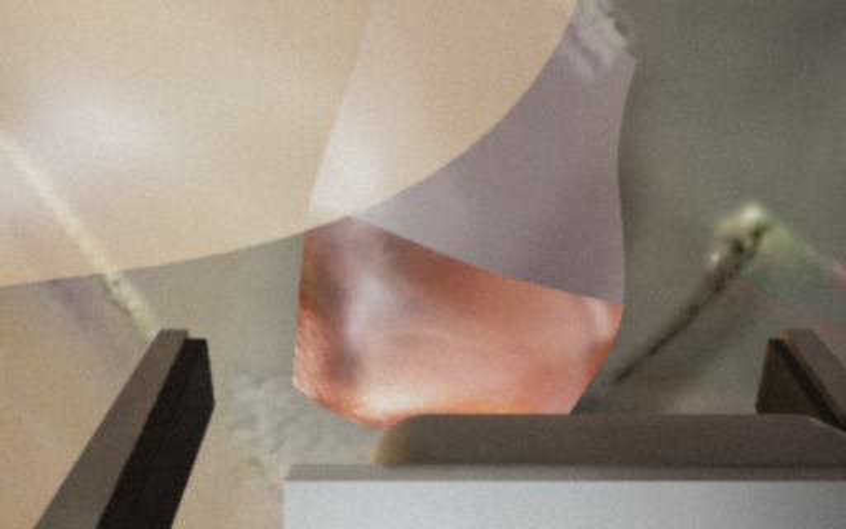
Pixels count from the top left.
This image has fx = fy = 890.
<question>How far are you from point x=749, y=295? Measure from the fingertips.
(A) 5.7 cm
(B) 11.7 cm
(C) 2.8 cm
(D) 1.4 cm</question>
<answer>(B)</answer>
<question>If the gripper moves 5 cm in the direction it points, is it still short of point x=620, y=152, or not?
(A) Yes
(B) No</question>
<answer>(A)</answer>
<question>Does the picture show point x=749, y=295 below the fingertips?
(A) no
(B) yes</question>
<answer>(A)</answer>
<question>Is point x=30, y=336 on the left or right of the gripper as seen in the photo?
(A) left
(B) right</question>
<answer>(A)</answer>
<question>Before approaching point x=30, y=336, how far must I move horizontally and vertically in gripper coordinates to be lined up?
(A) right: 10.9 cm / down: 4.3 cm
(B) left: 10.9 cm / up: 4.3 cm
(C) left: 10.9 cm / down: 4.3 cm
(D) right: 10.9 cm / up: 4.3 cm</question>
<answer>(C)</answer>
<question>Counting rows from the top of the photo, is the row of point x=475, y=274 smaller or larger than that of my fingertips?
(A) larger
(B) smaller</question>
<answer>(B)</answer>
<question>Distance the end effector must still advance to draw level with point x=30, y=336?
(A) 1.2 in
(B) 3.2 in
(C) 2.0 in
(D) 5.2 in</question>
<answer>(B)</answer>
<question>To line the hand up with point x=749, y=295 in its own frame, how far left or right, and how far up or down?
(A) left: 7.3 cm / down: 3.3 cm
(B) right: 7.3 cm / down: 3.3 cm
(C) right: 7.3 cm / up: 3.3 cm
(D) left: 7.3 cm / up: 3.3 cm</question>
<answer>(B)</answer>
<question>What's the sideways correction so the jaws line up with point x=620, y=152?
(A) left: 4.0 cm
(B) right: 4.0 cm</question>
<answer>(B)</answer>
